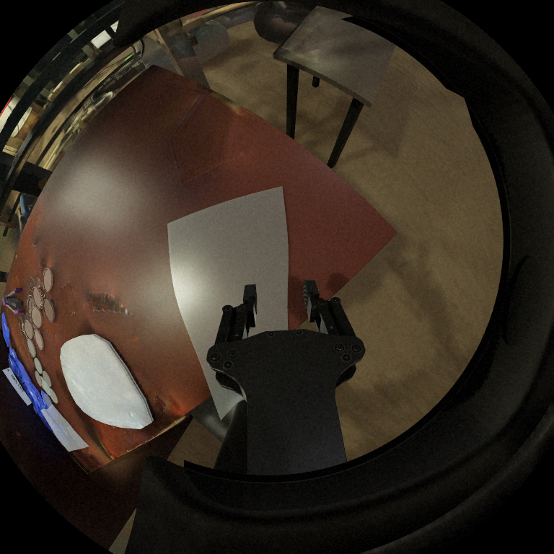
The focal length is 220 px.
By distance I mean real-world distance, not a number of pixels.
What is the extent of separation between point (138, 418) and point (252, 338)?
267 millimetres

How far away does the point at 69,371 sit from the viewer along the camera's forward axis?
0.231 meters

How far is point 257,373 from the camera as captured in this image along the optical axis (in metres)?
0.106

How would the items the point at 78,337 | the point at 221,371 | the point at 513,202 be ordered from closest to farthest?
the point at 513,202 → the point at 221,371 → the point at 78,337

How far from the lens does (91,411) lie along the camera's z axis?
23.1 centimetres

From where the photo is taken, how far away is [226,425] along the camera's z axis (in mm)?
729

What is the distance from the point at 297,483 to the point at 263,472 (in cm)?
8.6

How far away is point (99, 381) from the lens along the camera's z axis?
22.9 cm

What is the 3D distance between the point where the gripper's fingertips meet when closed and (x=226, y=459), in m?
0.518

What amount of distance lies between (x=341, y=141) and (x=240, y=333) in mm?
840

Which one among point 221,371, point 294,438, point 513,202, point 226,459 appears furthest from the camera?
point 226,459

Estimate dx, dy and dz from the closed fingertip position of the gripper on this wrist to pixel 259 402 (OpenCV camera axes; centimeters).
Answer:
(-1.1, 5.0, -8.6)

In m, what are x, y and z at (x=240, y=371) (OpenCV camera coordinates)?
(-0.019, 0.049, 0.107)

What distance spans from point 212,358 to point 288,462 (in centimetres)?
6.7

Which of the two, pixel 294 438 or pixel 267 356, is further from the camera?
pixel 267 356

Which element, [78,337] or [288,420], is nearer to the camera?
[288,420]

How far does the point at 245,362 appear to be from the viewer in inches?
4.39

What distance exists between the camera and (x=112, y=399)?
0.228 meters

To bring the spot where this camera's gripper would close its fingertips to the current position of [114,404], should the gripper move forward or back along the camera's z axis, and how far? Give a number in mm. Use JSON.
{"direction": "forward", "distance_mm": 49}

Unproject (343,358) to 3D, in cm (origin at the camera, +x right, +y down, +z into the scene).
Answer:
(3.6, 4.4, 11.1)

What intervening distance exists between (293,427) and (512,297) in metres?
0.099

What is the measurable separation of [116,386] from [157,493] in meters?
0.337

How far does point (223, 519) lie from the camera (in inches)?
0.44

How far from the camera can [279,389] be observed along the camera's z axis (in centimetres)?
9.9

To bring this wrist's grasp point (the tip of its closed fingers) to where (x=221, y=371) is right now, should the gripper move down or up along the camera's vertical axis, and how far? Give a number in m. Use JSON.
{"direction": "down", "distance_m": 0.041}

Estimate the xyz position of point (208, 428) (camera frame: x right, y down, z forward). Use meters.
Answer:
(-0.283, 0.625, 0.732)

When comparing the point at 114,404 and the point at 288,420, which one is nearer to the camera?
the point at 288,420
